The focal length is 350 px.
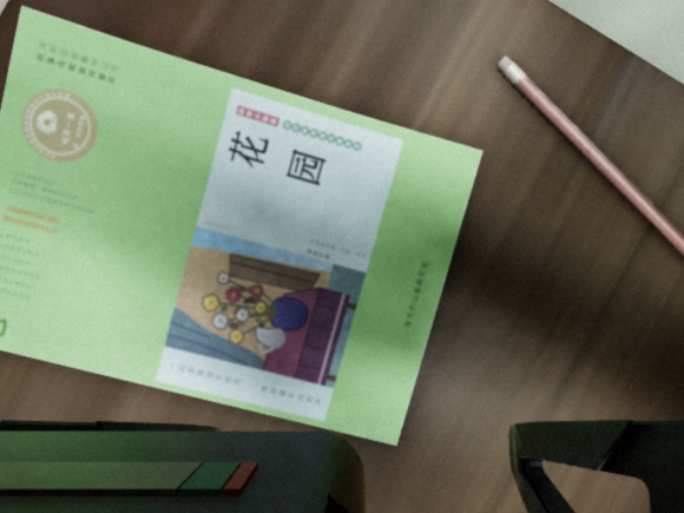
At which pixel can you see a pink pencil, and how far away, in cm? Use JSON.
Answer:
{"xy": [508, 67], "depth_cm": 19.1}

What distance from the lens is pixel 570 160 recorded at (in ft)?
0.651

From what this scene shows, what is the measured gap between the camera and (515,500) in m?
0.204

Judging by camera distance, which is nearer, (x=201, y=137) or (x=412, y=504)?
(x=201, y=137)

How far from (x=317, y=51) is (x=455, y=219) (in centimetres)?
12.3

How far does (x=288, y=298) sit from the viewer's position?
0.617 ft

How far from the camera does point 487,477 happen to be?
204 millimetres

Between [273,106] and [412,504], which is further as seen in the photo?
[412,504]

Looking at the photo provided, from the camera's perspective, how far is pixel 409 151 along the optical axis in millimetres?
181

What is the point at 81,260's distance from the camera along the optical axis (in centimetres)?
18.8

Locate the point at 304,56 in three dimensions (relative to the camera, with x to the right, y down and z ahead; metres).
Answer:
(-0.020, -0.113, 0.199)

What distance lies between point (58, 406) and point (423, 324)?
0.204 metres

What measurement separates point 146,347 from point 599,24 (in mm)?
314

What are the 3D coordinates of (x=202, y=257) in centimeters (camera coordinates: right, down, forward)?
(-7.1, 0.1, 18.7)

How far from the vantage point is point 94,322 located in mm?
191

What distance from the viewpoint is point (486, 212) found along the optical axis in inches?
7.87

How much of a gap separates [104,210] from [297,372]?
0.127 meters
